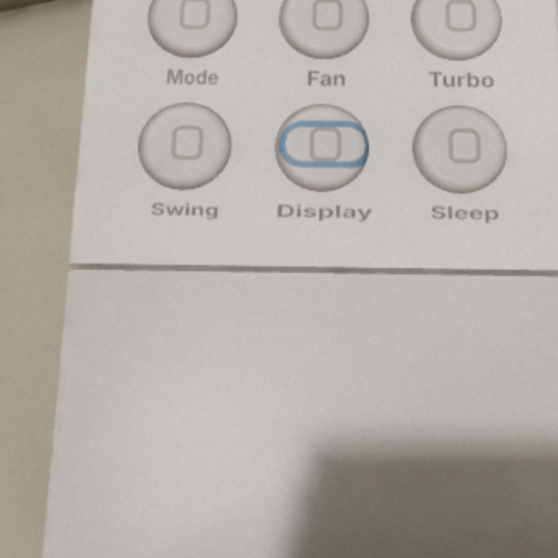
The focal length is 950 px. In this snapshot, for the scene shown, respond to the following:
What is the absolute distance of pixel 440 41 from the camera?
106 millimetres

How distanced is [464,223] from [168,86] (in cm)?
3.7

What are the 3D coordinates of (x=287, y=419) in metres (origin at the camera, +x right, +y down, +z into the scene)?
(0.001, 0.014, 0.097)

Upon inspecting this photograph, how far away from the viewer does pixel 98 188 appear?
0.343ft

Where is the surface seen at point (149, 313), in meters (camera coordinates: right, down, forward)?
(-0.014, 0.004, 0.101)

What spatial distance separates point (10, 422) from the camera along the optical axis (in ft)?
0.768

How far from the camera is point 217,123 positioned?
105mm

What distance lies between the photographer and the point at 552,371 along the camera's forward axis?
9.7cm

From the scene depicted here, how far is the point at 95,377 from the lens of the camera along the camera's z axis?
99mm

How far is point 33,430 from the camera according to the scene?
0.765 ft

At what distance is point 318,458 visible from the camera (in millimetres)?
96

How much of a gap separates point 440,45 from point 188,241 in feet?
0.118

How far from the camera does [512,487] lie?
0.309 ft

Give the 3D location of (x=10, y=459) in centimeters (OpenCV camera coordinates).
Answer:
(-6.5, 4.3, 23.1)
